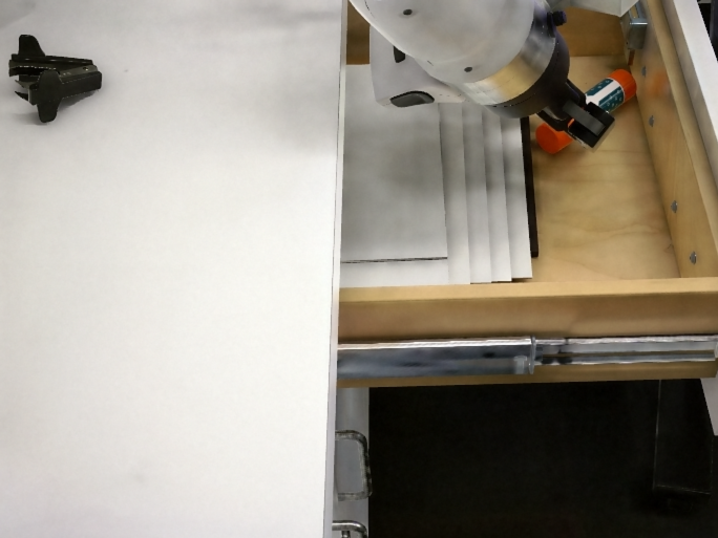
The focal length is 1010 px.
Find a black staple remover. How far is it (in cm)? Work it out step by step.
Pixel: (61, 72)
Endpoints: (25, 34), (68, 97)
Size in the image = sqrt((68 - 25)**2 + (97 - 34)**2) = 76 px
Real size ~ 4.9 cm
Distance = focal length * real size / size in the image = 1010 * 4.9 / 76 = 65.1 cm
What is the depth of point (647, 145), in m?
0.859
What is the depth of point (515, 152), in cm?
83.9
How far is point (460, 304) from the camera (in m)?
0.659
